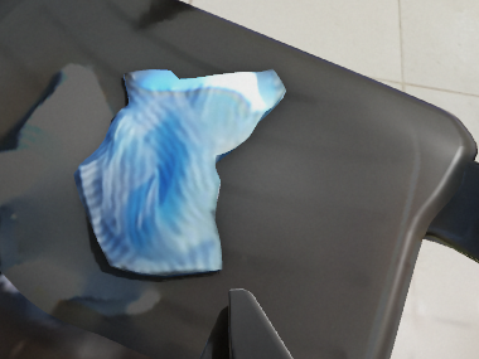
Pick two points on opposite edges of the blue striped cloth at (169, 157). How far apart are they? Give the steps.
Actual size: about 14.6 cm
Opposite edges: (129, 271), (199, 76)
Size in pixels = sqrt((199 - 129)^2 + (271 - 76)^2) = 207 px
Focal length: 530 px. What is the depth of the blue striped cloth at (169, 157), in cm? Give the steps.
Depth = focal length * actual size / size in pixels = 530 * 14.6 / 207 = 37.4 cm
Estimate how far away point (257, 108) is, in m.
0.39
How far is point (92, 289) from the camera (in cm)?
33.7
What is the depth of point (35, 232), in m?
0.34
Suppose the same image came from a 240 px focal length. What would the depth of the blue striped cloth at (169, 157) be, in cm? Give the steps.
Depth = focal length * actual size / size in pixels = 240 * 14.6 / 207 = 16.9 cm
